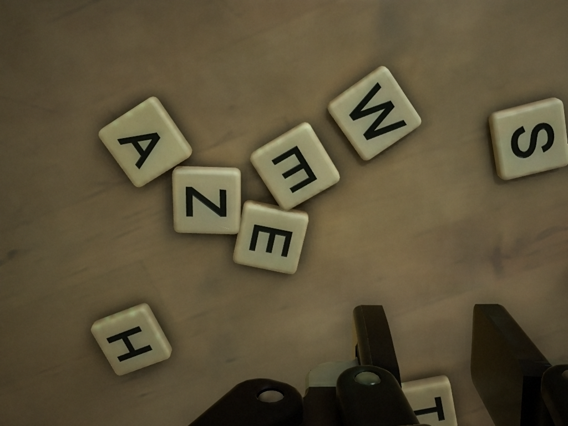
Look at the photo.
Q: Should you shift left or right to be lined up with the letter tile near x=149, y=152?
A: Should be left.
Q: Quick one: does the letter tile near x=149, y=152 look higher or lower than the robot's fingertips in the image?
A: In the image, the letter tile near x=149, y=152 appears higher than the robot's fingertips.
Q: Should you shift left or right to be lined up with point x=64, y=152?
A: Should be left.
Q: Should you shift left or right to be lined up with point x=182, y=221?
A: Should be left.
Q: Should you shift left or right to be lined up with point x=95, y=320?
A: Should be left.
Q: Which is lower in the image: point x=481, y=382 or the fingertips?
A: Point x=481, y=382 is lower in the image.
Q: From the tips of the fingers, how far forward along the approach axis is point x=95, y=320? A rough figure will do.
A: That'd be 3cm.
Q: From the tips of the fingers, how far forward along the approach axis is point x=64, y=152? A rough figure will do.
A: Roughly 2cm ahead of the tips.
